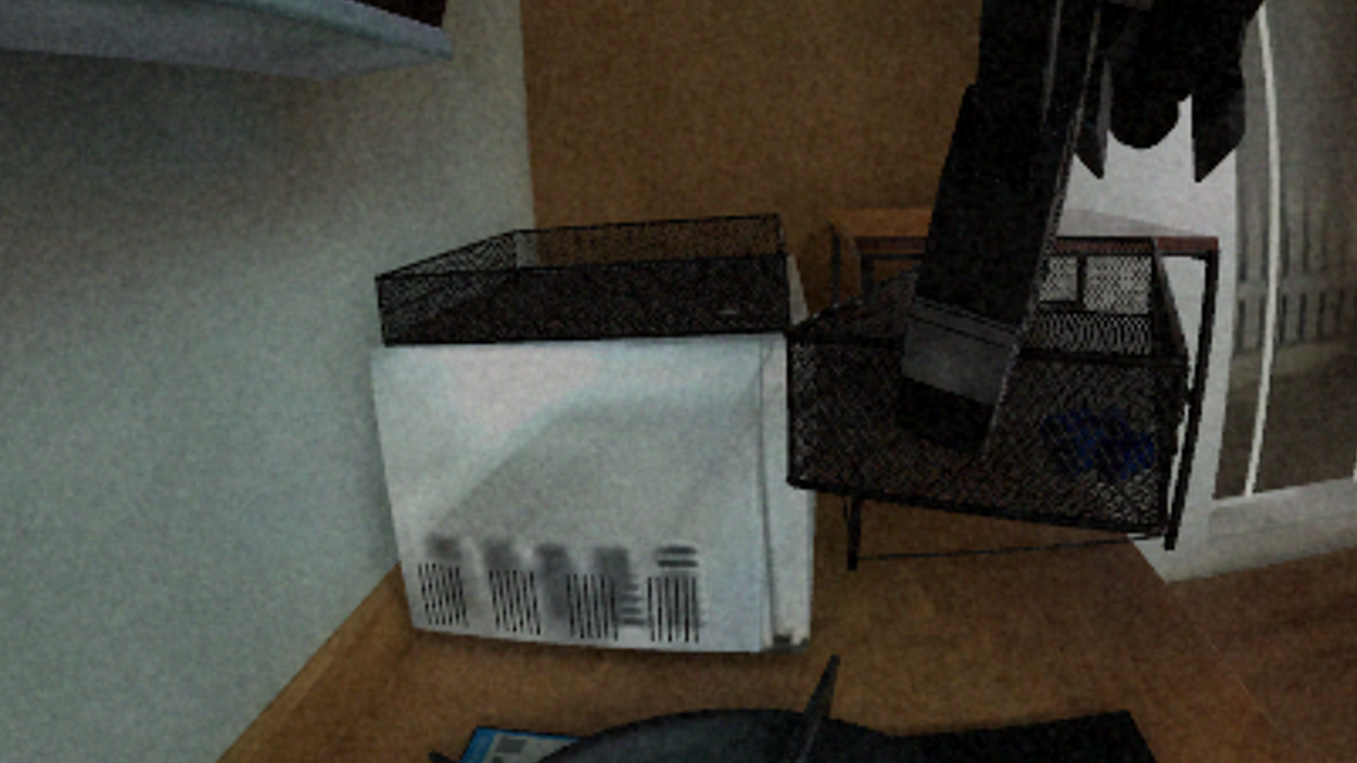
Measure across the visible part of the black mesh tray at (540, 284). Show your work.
True span ≈ 26.7 cm
Edges: (378, 293), (786, 272)
Apparent span = √((786 - 378)² + (293 - 272)²) = 409 px
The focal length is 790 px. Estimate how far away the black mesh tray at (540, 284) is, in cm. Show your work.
Depth = focal length · true span / apparent span = 790 · 26.7 / 409 = 51.6 cm
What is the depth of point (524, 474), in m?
0.496
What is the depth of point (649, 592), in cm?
49.5
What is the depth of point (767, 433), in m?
0.462
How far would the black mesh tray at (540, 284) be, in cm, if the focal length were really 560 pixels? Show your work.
Depth = focal length · true span / apparent span = 560 · 26.7 / 409 = 36.6 cm
